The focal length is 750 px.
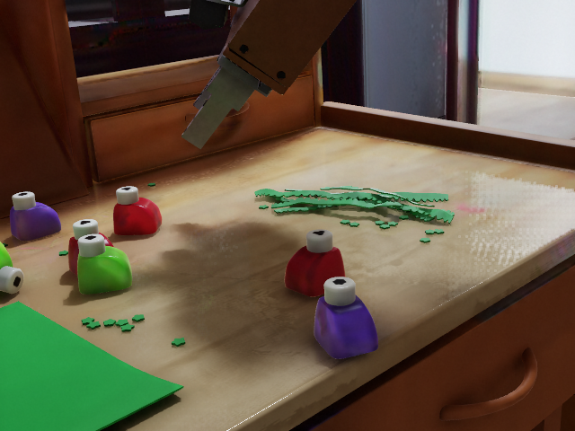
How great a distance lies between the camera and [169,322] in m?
0.41

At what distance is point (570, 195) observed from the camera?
57.0 centimetres

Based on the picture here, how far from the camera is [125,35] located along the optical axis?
7.037 ft

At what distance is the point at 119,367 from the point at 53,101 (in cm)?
34.7

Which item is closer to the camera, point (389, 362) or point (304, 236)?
point (389, 362)

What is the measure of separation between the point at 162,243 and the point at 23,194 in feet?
0.36

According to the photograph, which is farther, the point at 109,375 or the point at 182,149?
the point at 182,149

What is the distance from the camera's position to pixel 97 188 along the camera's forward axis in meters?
0.66

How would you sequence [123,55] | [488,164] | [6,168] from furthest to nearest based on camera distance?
[123,55] > [488,164] > [6,168]

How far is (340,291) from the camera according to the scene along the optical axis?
364 mm

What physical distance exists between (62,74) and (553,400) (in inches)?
17.95

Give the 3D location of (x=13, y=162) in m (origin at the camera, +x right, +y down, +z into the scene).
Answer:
(-0.224, -0.044, 0.615)

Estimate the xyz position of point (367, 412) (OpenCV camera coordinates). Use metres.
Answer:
(0.040, 0.099, 0.378)

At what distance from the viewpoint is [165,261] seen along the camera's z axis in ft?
1.61

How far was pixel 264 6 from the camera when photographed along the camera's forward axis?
422mm

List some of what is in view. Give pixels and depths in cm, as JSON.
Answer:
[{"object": "purple craft punch", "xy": [347, 328], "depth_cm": 35.8}, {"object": "red craft punch", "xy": [321, 256], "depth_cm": 42.8}, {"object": "green strip", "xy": [424, 197], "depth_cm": 57.5}, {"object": "green craft punch", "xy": [115, 276], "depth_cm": 44.7}]

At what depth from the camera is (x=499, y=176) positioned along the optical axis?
624 millimetres

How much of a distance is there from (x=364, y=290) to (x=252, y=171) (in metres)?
0.27
